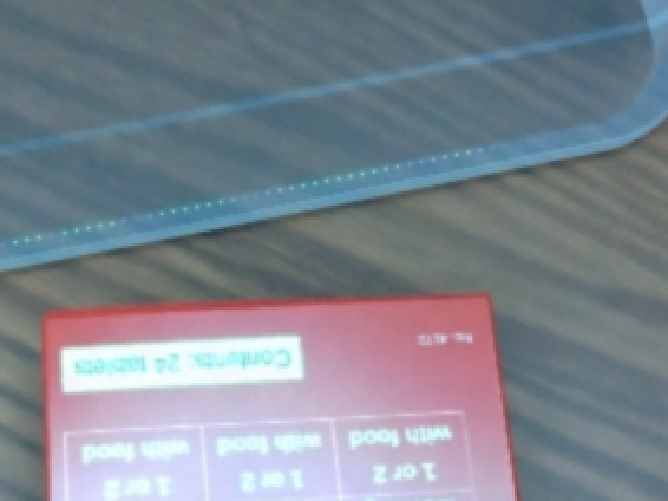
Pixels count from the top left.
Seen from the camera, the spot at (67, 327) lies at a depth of 7 in.
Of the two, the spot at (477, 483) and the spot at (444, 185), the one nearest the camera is the spot at (477, 483).
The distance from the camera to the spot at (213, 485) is 7 in.
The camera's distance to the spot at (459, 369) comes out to 8 in.
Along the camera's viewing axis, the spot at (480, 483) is 7 in out.
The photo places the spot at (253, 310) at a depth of 8 in.
